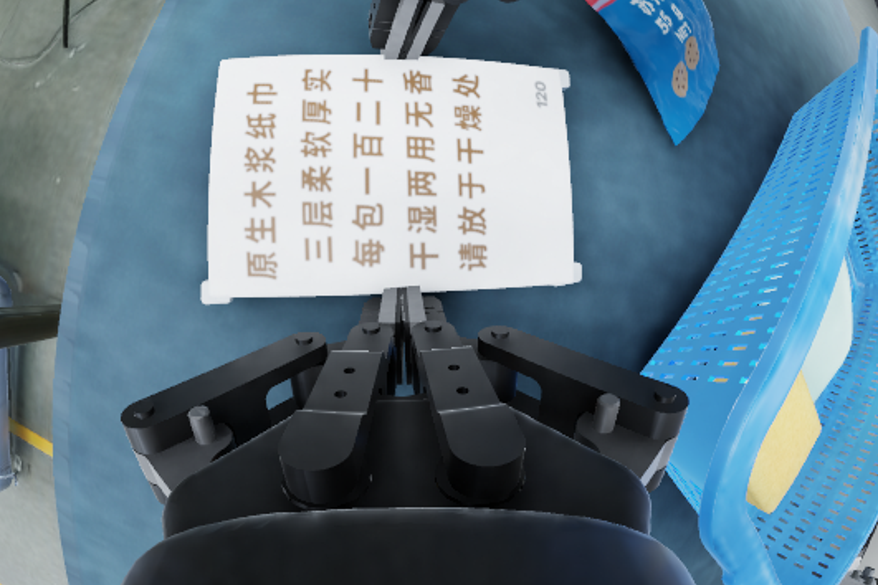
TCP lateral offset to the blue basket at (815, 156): right: 22.5 cm
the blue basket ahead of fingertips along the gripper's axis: 0.8 cm
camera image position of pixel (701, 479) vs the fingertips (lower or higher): lower
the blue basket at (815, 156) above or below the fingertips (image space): above
